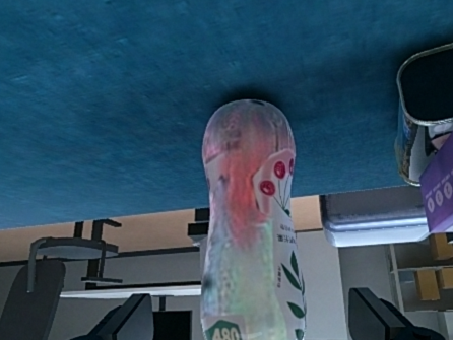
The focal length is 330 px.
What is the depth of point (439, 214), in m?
0.212
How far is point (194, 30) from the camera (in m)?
0.176
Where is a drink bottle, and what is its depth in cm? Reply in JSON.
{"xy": [267, 272], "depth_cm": 18.8}
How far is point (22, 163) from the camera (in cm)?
32.4
